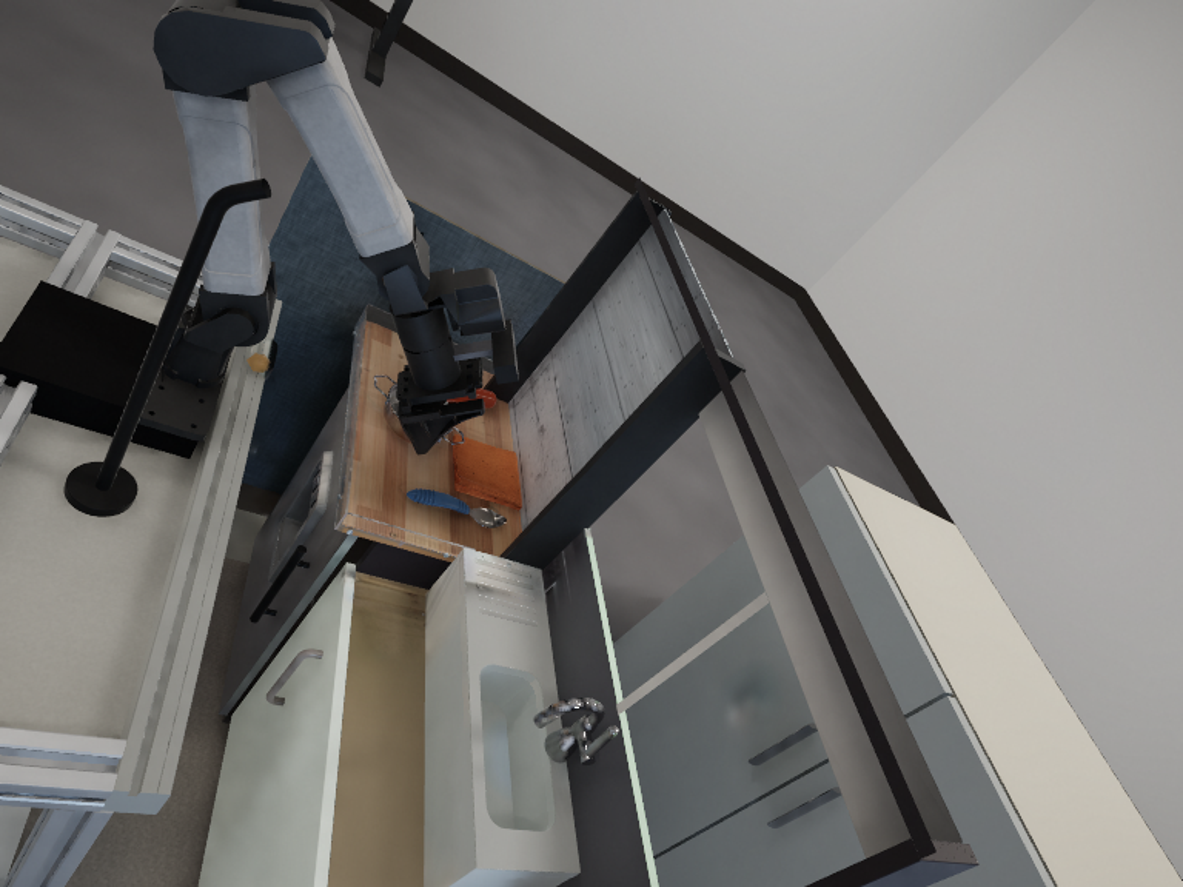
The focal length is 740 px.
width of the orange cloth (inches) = 3.8
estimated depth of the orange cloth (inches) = 39.7
